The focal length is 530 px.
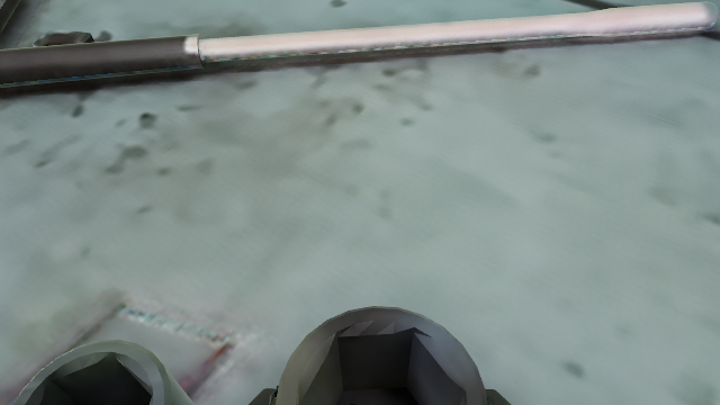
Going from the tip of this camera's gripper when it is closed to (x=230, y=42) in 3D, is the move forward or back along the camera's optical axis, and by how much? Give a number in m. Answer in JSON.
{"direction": "forward", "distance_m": 0.098}

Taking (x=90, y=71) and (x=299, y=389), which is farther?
(x=90, y=71)

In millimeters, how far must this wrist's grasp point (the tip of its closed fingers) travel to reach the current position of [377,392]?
4

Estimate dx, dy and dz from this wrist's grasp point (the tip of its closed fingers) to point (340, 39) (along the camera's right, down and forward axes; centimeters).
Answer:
(-1.1, -9.7, 10.0)

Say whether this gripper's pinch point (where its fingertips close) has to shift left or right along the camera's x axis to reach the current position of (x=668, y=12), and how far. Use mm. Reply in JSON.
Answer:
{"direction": "right", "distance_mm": 111}

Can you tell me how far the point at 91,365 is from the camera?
87 mm

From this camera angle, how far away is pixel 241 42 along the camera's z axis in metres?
0.191

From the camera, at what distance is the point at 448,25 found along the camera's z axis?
0.195 meters

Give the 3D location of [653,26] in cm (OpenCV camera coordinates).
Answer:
(10.9, -6.6, 19.8)

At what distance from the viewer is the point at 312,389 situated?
0.075m

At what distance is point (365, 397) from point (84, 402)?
0.163ft

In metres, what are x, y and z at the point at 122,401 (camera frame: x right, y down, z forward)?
(-0.044, 0.037, 0.099)

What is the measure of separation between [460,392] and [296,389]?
0.022 meters

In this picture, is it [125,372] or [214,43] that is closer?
[125,372]

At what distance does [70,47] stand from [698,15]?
0.229 m

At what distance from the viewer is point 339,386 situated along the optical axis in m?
0.090

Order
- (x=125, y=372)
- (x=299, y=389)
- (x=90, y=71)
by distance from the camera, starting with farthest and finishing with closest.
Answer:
(x=90, y=71) → (x=125, y=372) → (x=299, y=389)

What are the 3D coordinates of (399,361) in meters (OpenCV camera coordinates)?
(0.006, 0.026, 0.086)

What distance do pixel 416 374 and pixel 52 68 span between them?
0.564 feet

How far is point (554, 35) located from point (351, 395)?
160 mm

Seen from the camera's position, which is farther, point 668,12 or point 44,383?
point 668,12

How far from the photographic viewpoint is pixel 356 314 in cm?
7.9

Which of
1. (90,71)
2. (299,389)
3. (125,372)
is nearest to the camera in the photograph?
(299,389)

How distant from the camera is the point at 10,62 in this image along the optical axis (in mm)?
185

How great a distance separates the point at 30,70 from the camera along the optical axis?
186 millimetres

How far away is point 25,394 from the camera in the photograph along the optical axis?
83 mm

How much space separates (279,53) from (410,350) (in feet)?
0.459
